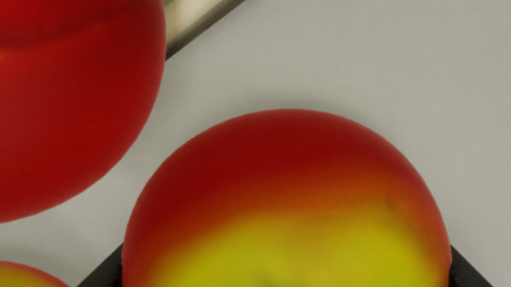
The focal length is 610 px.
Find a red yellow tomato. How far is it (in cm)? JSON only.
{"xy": [301, 235], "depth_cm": 10.7}
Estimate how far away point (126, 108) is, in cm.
10.3
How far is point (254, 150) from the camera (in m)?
0.116
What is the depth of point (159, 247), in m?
0.114
